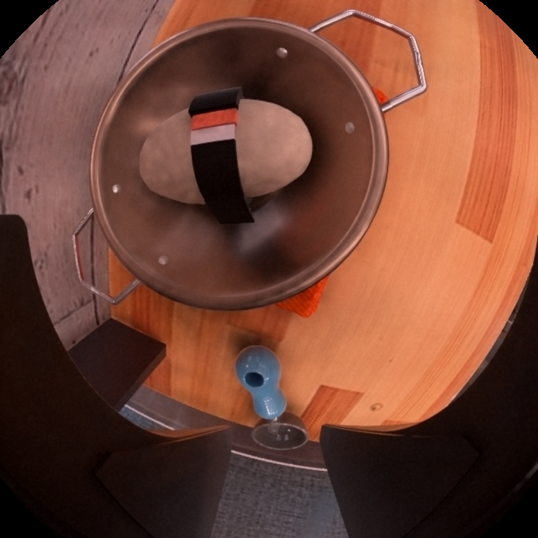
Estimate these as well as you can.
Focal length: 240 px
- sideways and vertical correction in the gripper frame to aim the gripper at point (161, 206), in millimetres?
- Left: 47 millimetres and up: 103 millimetres.
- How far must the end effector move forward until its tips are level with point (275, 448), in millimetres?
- 28 millimetres.
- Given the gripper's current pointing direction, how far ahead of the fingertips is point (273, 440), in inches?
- 1.3 inches.
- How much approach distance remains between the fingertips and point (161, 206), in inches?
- 0.3 inches.
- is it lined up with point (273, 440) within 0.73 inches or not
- No.
